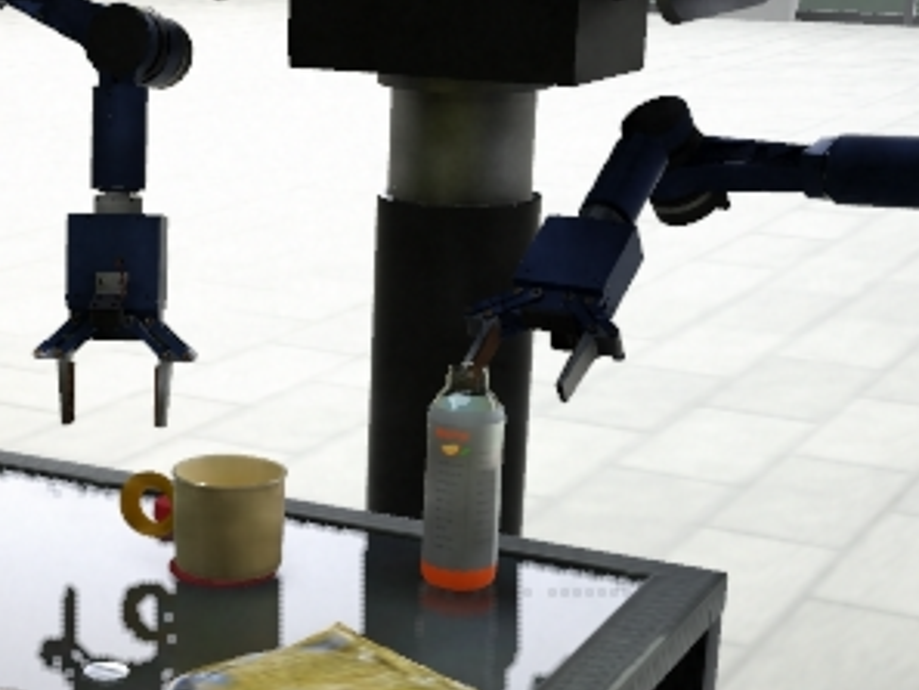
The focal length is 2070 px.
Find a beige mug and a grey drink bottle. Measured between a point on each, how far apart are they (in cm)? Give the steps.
Beige mug: pixel (224, 490), depth ≈ 160.6 cm
Grey drink bottle: pixel (478, 447), depth ≈ 158.8 cm
Offset in the image plane ≈ 19.7 cm
Depth offset = 160.6 − 158.8 = 1.8 cm
Straight-line distance = √(offset in the image plane² + depth offset²) = √(19.7² + 1.8²) = 19.8 cm
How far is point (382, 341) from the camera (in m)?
2.016
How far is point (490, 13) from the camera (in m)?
1.849
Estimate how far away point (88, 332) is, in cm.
177.4
